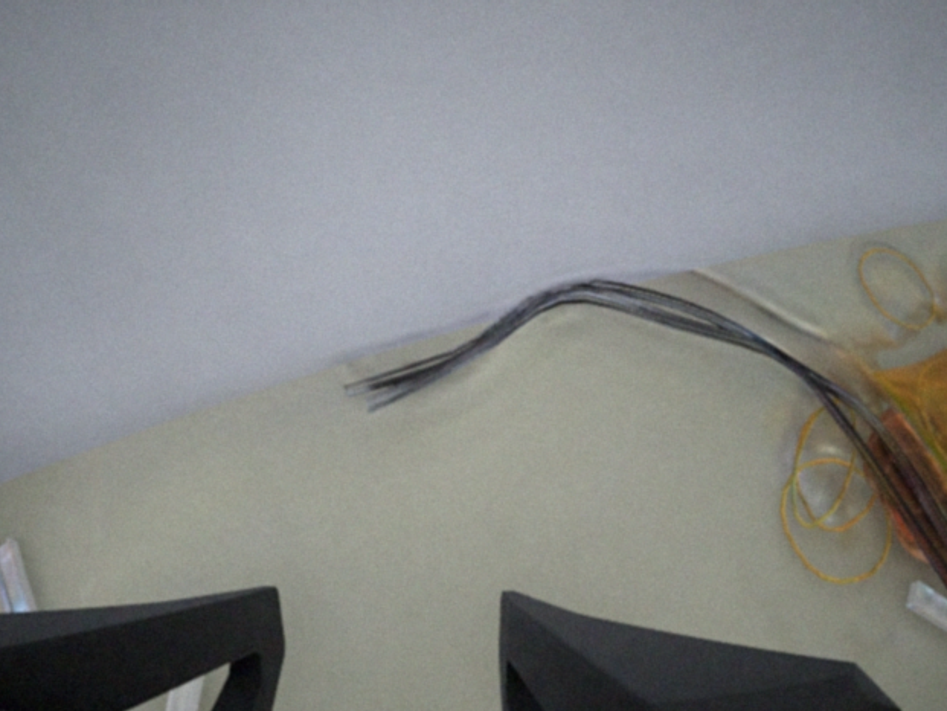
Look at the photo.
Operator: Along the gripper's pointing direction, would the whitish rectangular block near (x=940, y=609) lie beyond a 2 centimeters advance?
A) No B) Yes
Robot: B
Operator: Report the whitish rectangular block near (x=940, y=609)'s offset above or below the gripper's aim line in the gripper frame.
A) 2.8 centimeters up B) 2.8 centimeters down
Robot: B
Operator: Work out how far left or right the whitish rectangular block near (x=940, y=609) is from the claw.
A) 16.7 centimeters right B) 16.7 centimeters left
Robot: A
